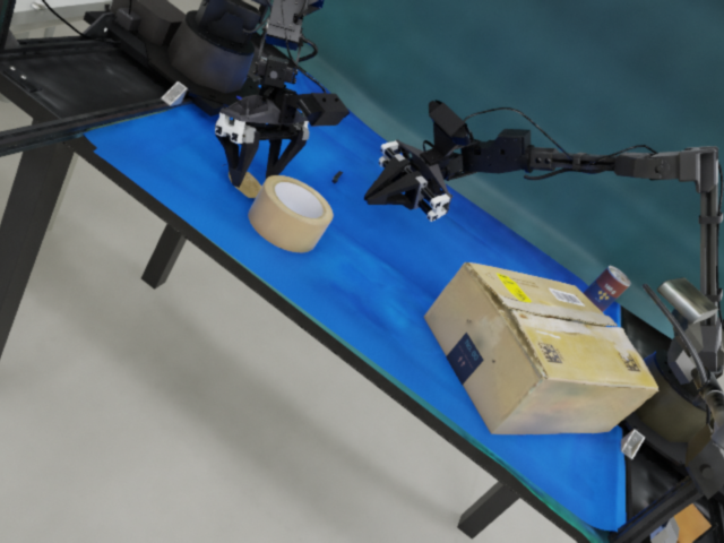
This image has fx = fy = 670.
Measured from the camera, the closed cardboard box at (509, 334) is 854 mm away.
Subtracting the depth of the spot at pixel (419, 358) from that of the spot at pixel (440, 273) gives 217 mm.
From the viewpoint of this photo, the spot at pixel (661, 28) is 1239 mm away.
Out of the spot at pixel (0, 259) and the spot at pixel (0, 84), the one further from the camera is the spot at pixel (0, 259).
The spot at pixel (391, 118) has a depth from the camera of 1452 mm.
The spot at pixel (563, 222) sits 1406 mm from the camera.
